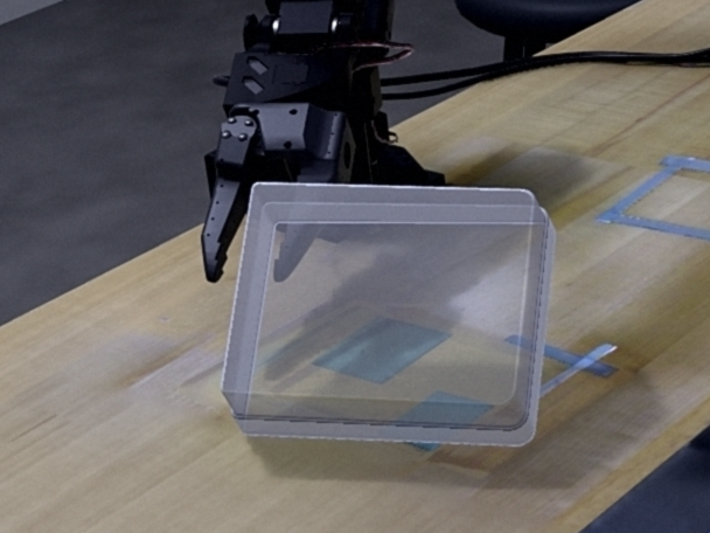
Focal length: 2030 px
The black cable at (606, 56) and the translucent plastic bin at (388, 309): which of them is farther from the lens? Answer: The black cable.
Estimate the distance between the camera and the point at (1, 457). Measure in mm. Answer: 1030 millimeters.
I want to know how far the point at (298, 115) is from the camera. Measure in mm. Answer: 1080 millimeters.
